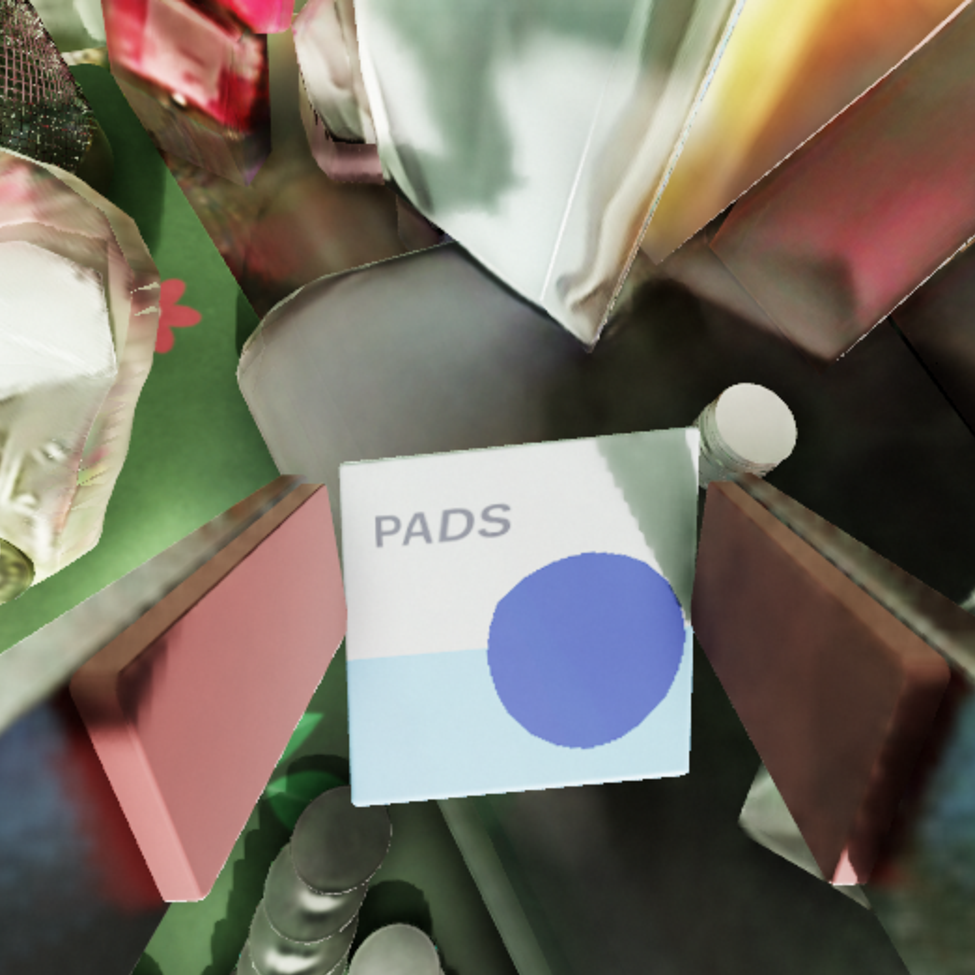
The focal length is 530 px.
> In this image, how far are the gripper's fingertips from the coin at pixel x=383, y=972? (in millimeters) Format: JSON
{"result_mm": 124}
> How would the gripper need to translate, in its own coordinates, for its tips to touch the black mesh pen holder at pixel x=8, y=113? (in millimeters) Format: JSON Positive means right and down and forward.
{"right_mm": -174, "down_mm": -93, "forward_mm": 159}
